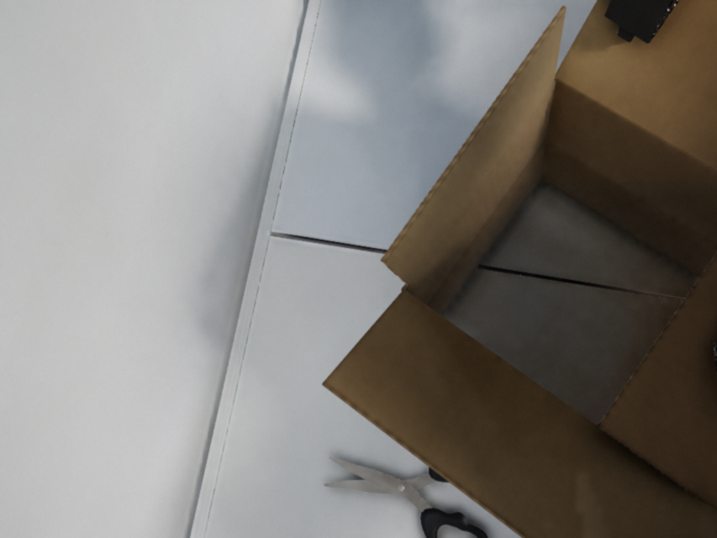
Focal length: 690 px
(1) depth check: point (650, 6) vs the black handled scissors at (429, 523), which is farther
Answer in a sentence.
Solution: The more distant is the black handled scissors at (429, 523).
(2) which is nearer, point (394, 304) or point (522, 491)
Answer in a sentence.
Solution: It looks like point (522, 491) is nearer.
(3) Calculate the distance from the black handled scissors at (429, 523) to point (522, 491). Tell me briefly.
Solution: approx 8.3 in
(4) How far away does point (427, 402) sit from the point where this was shot? Tell me briefly.
Solution: Somewhere near 12.8 in.
(5) In this picture, how far from the camera is point (535, 92)? Tell me briefly.
Solution: Approximately 13.8 in.
